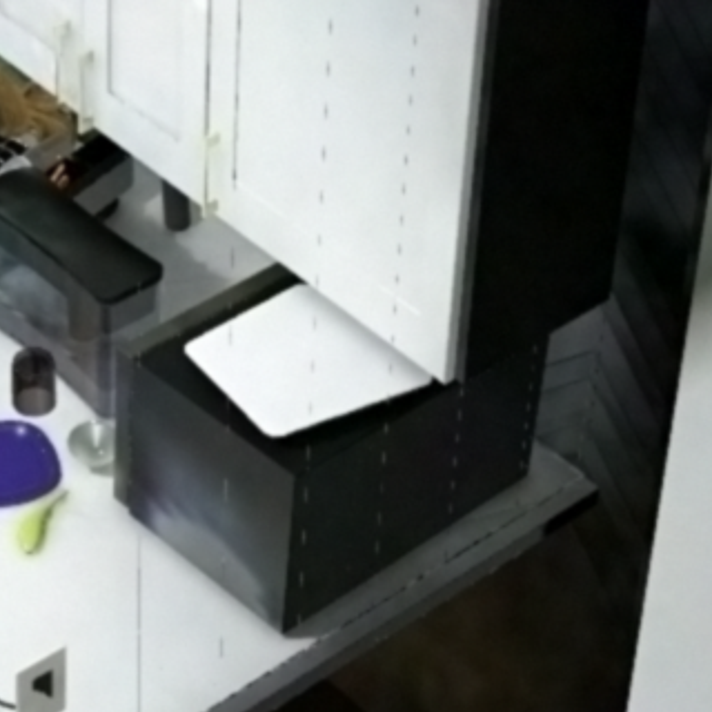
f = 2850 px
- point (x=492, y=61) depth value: 3.72 metres
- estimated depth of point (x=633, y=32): 3.92 metres
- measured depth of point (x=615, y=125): 4.01 metres
